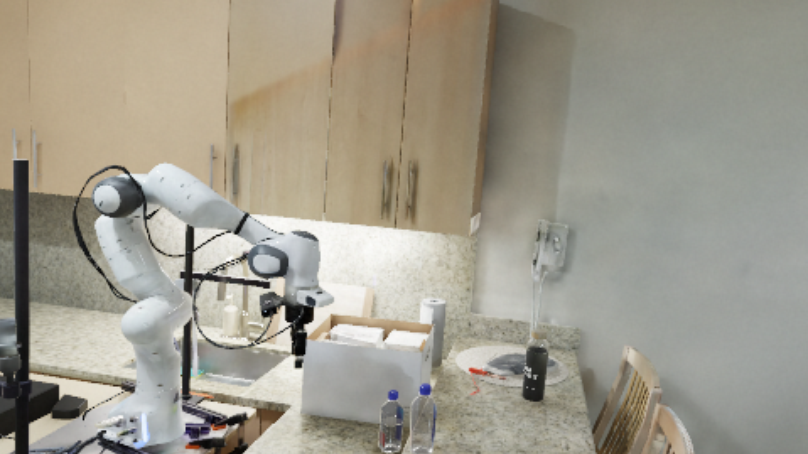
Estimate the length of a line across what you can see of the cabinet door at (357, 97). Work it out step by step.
Actual size ≈ 28.2 cm
Edge pixels: (330, 95), (404, 101)
Size in pixels = √((404 - 330)² + (101 - 95)²) = 74 px
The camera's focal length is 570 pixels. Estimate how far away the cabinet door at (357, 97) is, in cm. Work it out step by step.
Distance from the camera = focal length · actual size / size in pixels = 570 · 28.2 / 74 = 217.2 cm
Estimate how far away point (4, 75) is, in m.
2.391
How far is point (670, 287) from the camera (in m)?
2.292
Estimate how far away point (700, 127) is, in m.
2.191
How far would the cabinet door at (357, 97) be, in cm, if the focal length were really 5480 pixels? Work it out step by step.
Distance from the camera = focal length · actual size / size in pixels = 5480 · 28.2 / 74 = 2088.3 cm
